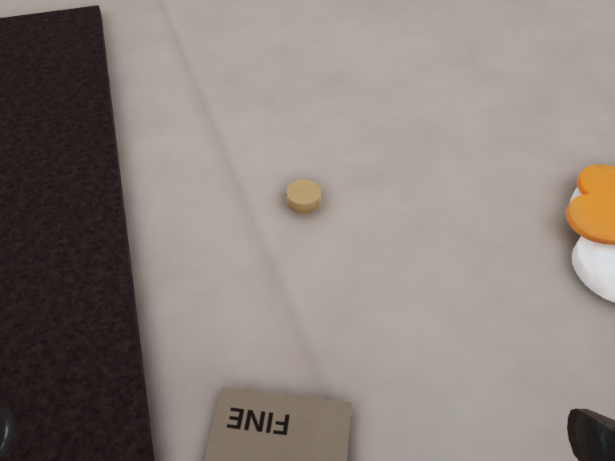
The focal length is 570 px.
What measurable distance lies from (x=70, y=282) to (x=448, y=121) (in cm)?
25.5

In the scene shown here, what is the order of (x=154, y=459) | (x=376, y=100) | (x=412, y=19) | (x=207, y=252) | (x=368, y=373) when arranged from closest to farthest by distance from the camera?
1. (x=154, y=459)
2. (x=368, y=373)
3. (x=207, y=252)
4. (x=376, y=100)
5. (x=412, y=19)

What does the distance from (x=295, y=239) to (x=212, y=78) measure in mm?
164

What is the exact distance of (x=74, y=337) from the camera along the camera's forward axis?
10.36 inches

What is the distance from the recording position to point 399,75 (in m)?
0.415

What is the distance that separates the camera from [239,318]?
0.917 ft

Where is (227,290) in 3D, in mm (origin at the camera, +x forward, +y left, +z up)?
(291, 41, -31)

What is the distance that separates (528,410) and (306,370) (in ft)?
0.327

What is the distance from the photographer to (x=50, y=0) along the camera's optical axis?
1.582ft

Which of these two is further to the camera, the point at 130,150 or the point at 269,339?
the point at 130,150

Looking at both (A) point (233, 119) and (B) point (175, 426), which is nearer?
(B) point (175, 426)

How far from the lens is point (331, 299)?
287mm

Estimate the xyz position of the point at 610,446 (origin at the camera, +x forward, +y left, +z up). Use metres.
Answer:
(0.089, -0.047, -0.034)

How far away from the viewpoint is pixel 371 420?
0.810ft

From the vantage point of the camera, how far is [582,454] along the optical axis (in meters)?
0.098

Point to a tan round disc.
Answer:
[307, 198]

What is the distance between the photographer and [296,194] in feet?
1.063

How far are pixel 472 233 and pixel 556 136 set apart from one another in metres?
0.110
